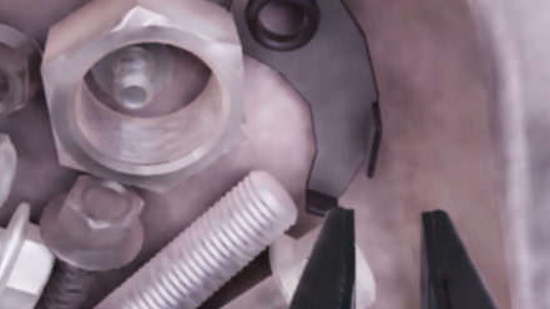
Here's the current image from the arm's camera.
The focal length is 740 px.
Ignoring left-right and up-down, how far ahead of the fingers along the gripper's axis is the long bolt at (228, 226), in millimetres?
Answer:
20 millimeters.
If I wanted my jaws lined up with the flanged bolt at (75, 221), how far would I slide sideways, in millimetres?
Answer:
43 millimeters to the left.
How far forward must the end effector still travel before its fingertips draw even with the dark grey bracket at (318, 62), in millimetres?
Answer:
26 millimeters.
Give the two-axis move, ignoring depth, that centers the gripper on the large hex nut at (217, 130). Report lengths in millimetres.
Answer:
23 millimeters to the left / 18 millimeters up.
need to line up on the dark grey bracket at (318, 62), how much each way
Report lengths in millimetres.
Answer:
10 millimeters to the left / 24 millimeters up.
